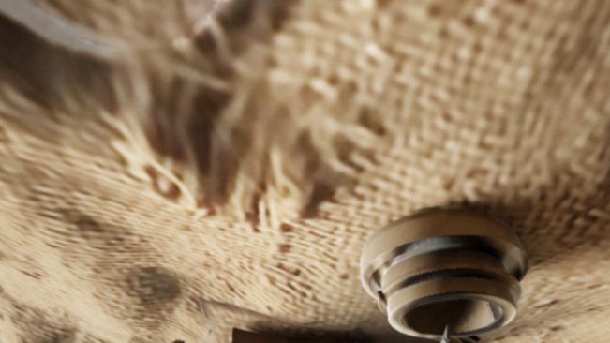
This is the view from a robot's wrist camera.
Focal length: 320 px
How far are point 583,121 and the metal bearing sleeve located at 408,272 from each other (cm)? Format: JSON
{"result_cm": 6.2}

What's the depth of point 583,121 in this frame (cm)? Format: JSON
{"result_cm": 8.0}

Point 138,97 is how far from point 334,158 (cm)? Format: JSON
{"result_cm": 5.3}

Quick one: depth of the metal bearing sleeve located at 408,272 (cm)? Format: JSON
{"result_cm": 9.6}

What distance is point 521,38 from the camera at (cm)? Format: JSON
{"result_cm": 6.9}

Let me know the depth of point 500,53. (in cm) Format: JSON
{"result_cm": 7.1}

